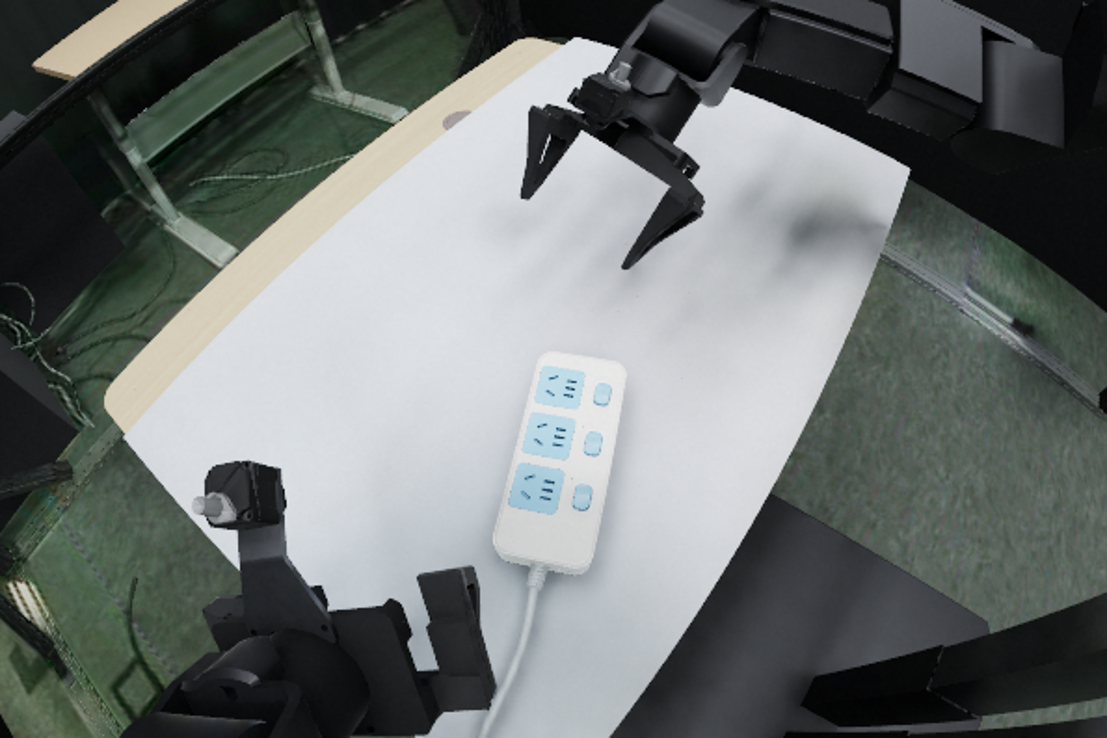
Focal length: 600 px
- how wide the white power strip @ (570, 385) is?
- 70 mm
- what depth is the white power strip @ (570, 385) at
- 452 mm
